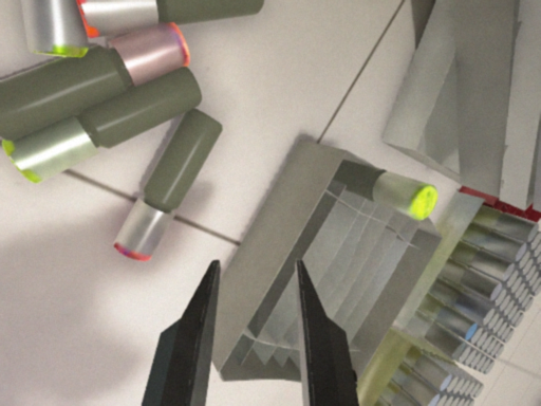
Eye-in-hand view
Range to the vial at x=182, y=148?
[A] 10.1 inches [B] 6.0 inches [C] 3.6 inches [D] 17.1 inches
B
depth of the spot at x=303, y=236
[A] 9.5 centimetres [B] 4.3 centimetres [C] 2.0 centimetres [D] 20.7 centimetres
D
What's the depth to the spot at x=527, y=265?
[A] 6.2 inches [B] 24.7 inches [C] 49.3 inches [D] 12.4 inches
D
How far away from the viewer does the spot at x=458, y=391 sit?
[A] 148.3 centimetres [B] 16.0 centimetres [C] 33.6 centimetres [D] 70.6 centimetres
C
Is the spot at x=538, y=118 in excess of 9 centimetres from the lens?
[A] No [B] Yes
B
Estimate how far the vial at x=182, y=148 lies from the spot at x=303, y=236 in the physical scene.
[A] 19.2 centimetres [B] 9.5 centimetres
B
